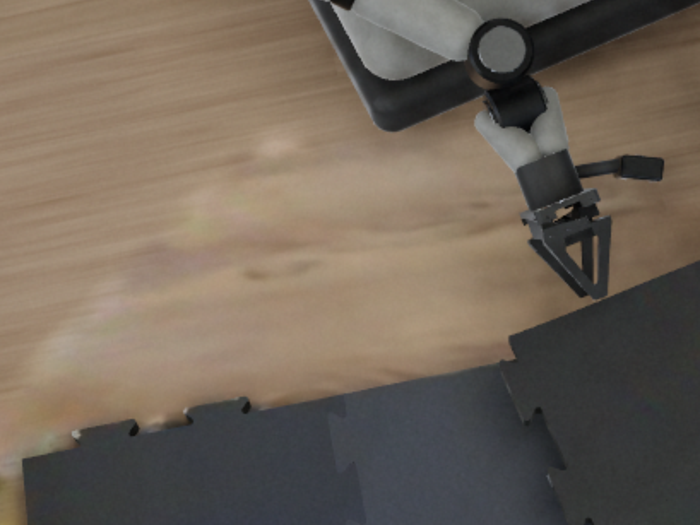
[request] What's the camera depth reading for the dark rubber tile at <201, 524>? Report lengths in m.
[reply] 1.93 m.
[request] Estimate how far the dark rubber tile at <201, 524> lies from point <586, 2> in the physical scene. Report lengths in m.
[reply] 0.68 m.
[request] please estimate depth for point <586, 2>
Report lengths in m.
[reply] 2.08 m.
